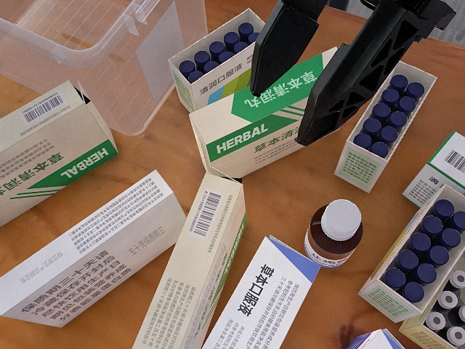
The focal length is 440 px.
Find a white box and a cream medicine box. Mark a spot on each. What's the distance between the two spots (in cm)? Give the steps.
White box: pixel (270, 311), depth ≈ 32.0 cm
Cream medicine box: pixel (215, 211), depth ≈ 33.7 cm
Offset across the image ≈ 8.1 cm
Depth offset = 33.7 - 32.0 = 1.7 cm
Total distance = √(offset across the image² + depth offset²) = √(8.1² + 1.7²) = 8.3 cm
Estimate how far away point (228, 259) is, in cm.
39.1
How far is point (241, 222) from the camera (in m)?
0.401
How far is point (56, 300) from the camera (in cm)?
35.4
